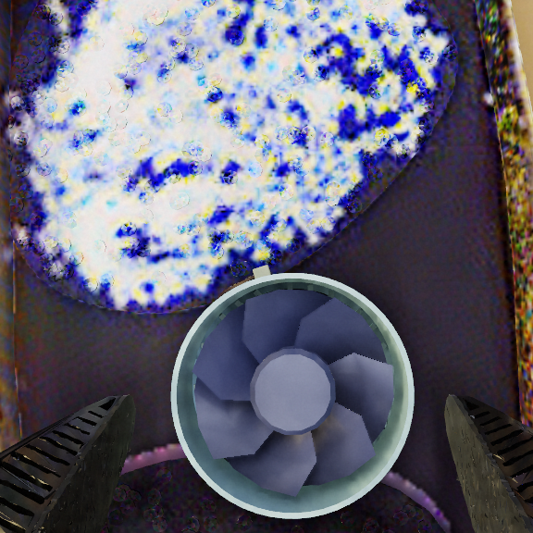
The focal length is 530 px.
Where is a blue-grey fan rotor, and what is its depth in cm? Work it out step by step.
Pixel: (266, 400)
Opposite edges: (198, 426), (383, 353)
Span in the image = sqrt((383 - 198)^2 + (426 - 353)^2) = 199 px
Real span ≈ 5.7 cm
Distance from the camera = focal length * real span / span in the image = 530 * 5.7 / 199 = 15.2 cm
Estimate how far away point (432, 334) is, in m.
0.163
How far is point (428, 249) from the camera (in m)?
0.164
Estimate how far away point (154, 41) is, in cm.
16.1
